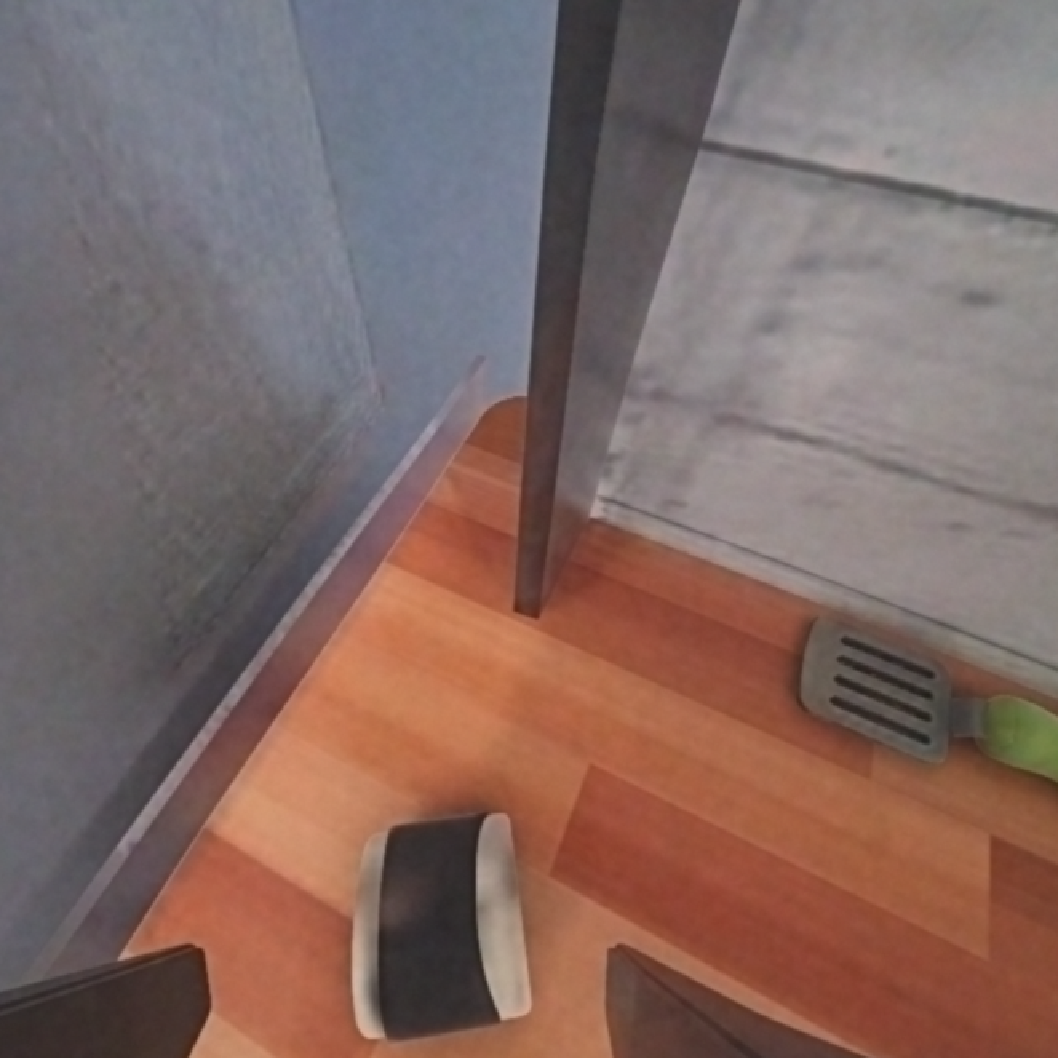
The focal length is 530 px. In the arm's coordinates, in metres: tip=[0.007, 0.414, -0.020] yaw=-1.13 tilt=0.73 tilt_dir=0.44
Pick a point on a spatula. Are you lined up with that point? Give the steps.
Spatula: at (998, 731)
Where the gripper would land if lowered vertically: (429, 941)
Gap right in the image ≈ 0.148 m
Gap up in the image ≈ 0.042 m
Image right, in the arm's axes = (cos(yaw), sin(yaw)) = (cos(-1.13), sin(-1.13)) = (0.427, -0.904)
Image up, in the arm's axes = (-sin(yaw), cos(yaw)) = (0.904, 0.427)
Move = gap right × image right + gap up × image up = 0.148 × (0.427, -0.904) + 0.042 × (0.904, 0.427) = (0.101, -0.116) m
Target = tip + move = (0.007, 0.414) + (0.101, -0.116) = (0.108, 0.298) m
Distance to move = √(0.101² + (-0.116)²) = 0.154 m
Lined up (within 0.02 m)? 0.154 ≥ 0.02, so no
